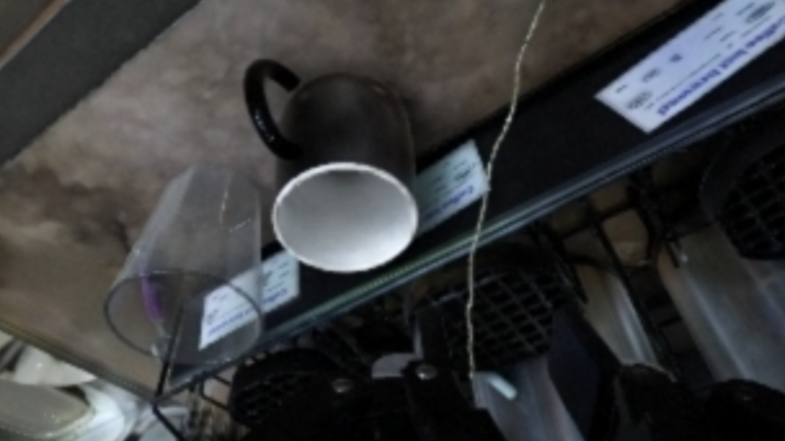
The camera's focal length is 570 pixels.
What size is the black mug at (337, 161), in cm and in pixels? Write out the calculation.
Actual span ≈ 12.2 cm
Edge pixels: (318, 75), (363, 270)
Span in pixels = √((363 − 318)² + (270 − 75)²) = 200 px
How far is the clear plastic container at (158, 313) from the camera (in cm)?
38.7
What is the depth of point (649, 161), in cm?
28.4
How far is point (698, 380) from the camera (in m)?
0.586
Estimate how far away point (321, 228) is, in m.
0.365
